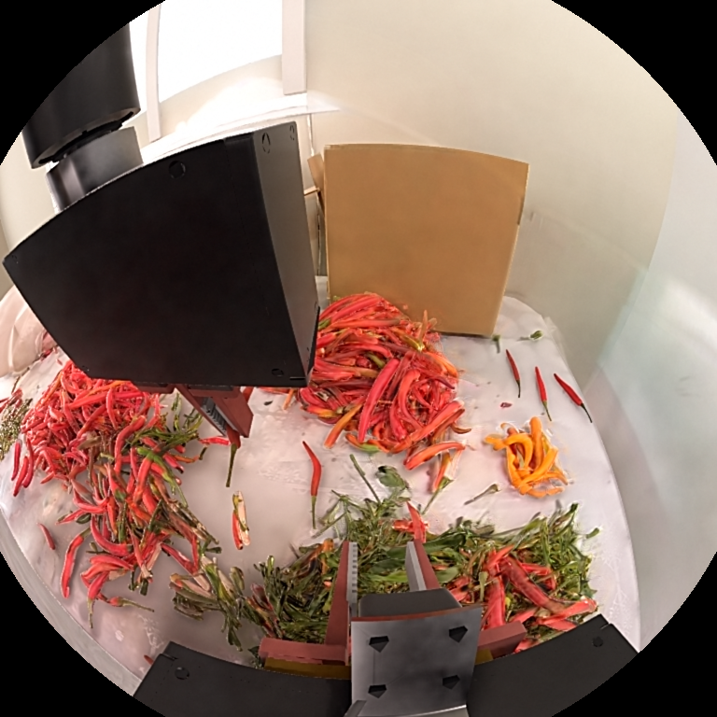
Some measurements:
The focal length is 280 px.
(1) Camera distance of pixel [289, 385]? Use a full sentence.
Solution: The distance from the camera to pixel [289, 385] is 104 mm.
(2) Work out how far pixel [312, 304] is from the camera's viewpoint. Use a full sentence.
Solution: Looking through the camera, pixel [312, 304] is about 112 mm away.
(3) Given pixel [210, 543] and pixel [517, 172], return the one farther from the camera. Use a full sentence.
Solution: From the camera's viewpoint, the farther of pixel [210, 543] and pixel [517, 172] is pixel [517, 172].
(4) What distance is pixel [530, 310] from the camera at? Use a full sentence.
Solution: Pixel [530, 310] lies at roughly 491 mm from the camera.
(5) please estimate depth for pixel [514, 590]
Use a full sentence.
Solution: The depth at pixel [514, 590] is 126 mm.
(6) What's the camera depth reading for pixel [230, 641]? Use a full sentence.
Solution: Pixel [230, 641] sits 120 mm from the camera.
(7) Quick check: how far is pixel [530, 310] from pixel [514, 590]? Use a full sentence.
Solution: A straight line from pixel [530, 310] to pixel [514, 590] would be 508 mm long.
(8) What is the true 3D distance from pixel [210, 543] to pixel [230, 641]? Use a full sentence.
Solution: The Euclidean distance from pixel [210, 543] to pixel [230, 641] measures 94 mm.
